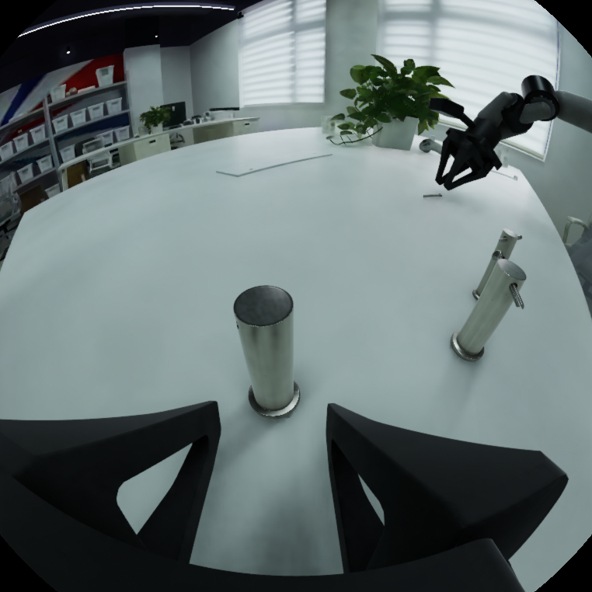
From where this photo was taken, how far away is the green plant @ (x=395, y=106)? Reply in plain English. Around 62.6cm.
How far are the wide silver metal pin @ (x=266, y=331) and the green plant @ (x=395, y=106) from each other? Reply in plain English. About 87.3cm apart.
What's the camera's distance to the wide silver metal pin @ (x=266, y=331)? Reply in plain English. 7.8cm or so.
What is the distance between the spot at pixel (x=195, y=242) and the spot at pixel (x=325, y=161), measured point to point? Reply in plain English. I get 40.9cm.
